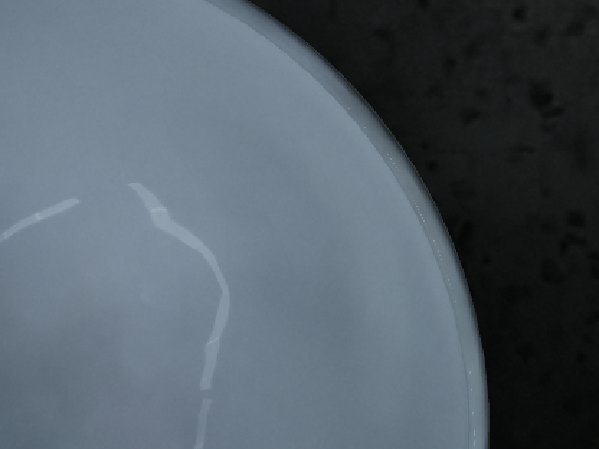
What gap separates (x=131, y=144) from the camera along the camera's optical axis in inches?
11.79

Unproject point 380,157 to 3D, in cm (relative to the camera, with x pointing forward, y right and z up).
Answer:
(24.0, 1.1, 0.9)

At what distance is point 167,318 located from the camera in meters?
0.308

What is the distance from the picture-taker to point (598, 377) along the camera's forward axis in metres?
0.295

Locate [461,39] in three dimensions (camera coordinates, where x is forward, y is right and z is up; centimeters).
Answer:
(29.0, 2.6, 3.0)

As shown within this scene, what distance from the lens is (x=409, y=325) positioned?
0.269m

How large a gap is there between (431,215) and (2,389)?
105 millimetres

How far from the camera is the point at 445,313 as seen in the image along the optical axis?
247mm

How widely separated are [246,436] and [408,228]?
6.4cm

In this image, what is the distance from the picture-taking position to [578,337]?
29.4 centimetres

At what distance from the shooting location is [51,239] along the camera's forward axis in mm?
308

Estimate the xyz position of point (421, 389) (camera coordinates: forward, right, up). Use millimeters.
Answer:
(266, 18, -25)

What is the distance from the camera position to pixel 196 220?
0.995ft

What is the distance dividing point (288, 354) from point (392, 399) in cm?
2.9

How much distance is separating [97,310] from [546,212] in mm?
81

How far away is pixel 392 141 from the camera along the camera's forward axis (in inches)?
9.27
